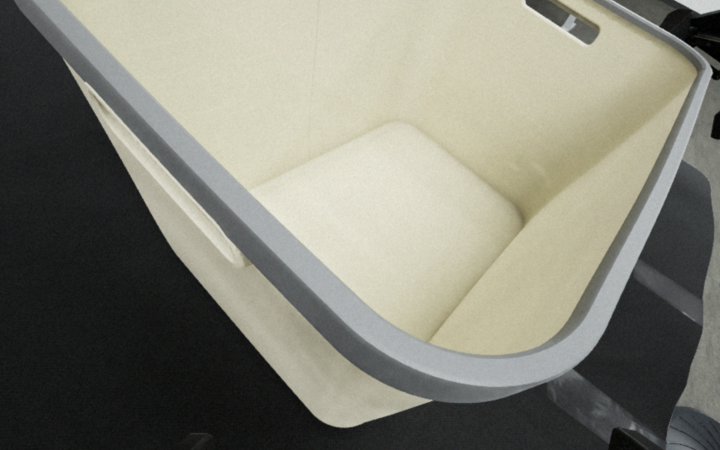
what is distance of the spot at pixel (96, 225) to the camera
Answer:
28.9 cm
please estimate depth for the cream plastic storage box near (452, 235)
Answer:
35.3 cm
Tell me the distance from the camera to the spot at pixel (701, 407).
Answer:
111.0 cm
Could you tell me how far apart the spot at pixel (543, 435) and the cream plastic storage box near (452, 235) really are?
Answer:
19.1 cm
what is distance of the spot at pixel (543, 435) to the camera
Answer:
25.2 cm
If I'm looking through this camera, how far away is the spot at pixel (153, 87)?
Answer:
21.3 cm
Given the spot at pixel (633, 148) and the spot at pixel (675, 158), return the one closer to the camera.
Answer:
the spot at pixel (675, 158)
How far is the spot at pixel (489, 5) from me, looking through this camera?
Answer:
32.8 cm
